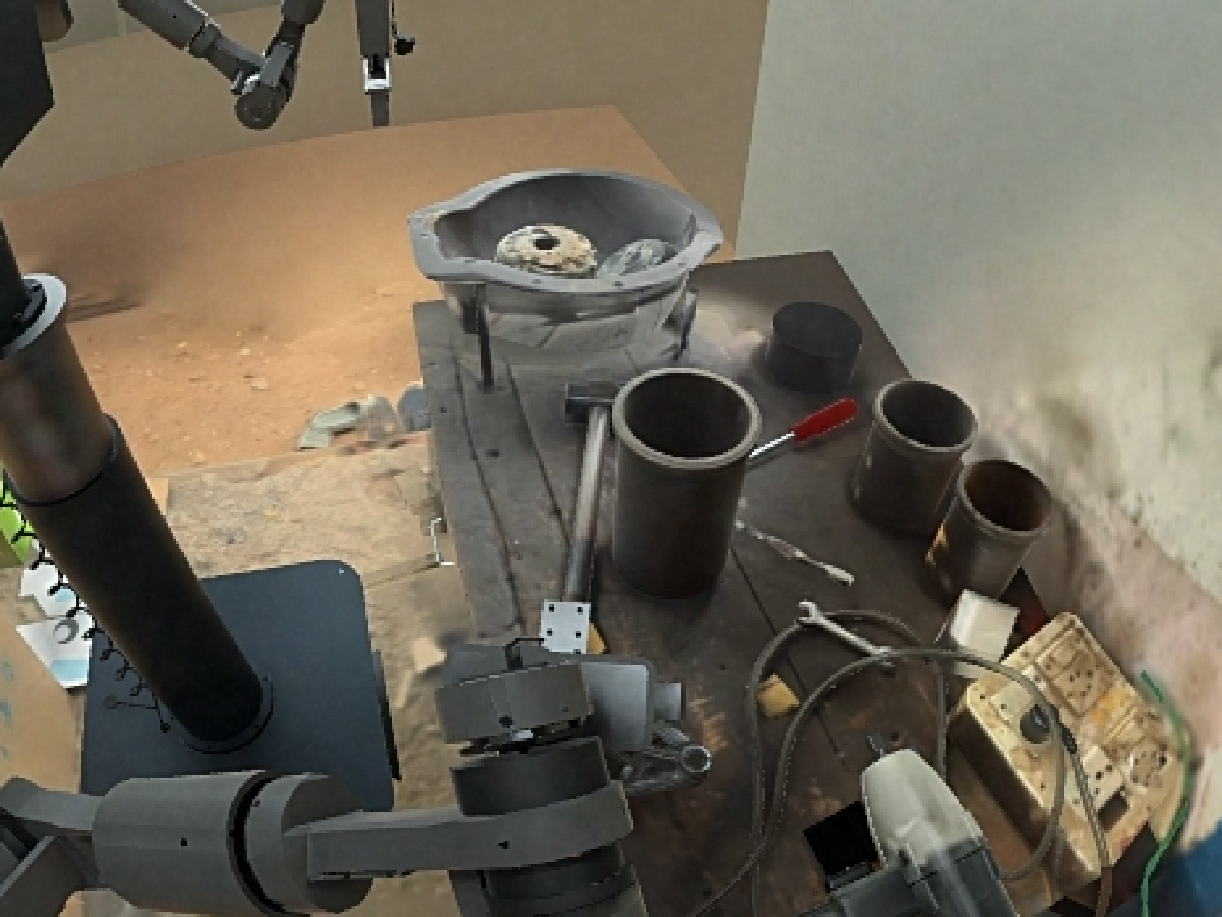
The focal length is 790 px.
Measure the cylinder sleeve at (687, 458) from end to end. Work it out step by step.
True span ≈ 21.1 cm
Edge pixels: (687, 367), (687, 596)
Span in the image = 596 − 367 = 229 px
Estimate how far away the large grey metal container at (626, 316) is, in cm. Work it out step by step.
True span ≈ 32.2 cm
Edge pixels: (447, 302), (706, 210)
Span in the image = √((706 − 447)² + (302 − 210)²) = 275 px
Distance from the camera = focal length × true span / span in the image = 790 × 32.2 / 275 = 92.5 cm
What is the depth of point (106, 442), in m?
0.703
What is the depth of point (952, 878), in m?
0.448
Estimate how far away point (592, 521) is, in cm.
74.8
